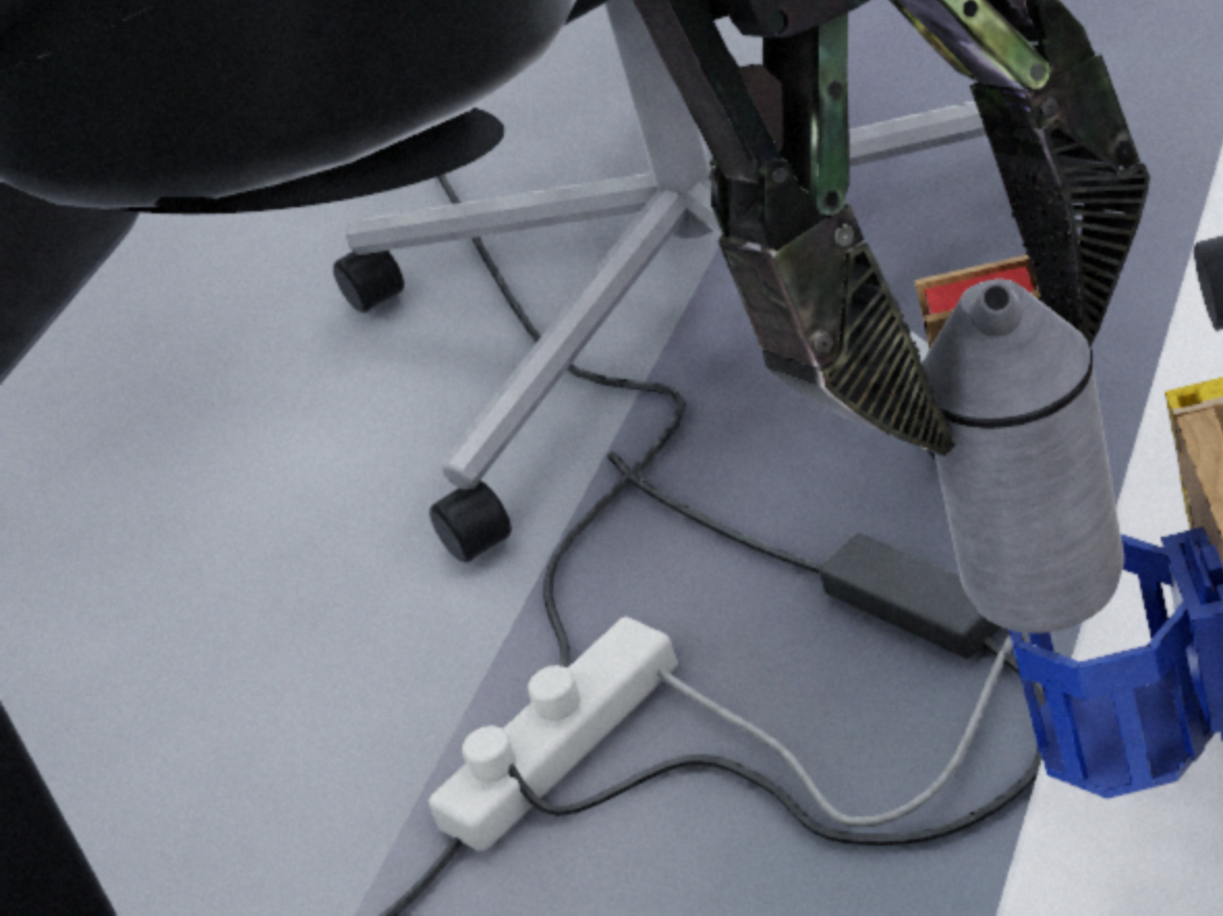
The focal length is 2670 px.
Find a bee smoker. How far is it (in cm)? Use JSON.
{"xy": [1033, 384], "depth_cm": 65.7}
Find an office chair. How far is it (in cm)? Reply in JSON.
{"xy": [683, 166], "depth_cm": 231.0}
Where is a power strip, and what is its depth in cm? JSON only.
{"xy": [488, 811], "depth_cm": 192.2}
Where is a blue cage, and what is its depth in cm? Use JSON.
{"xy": [1165, 682], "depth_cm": 76.8}
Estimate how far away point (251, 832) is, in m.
2.00
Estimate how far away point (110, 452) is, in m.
2.44
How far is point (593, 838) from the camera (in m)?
1.93
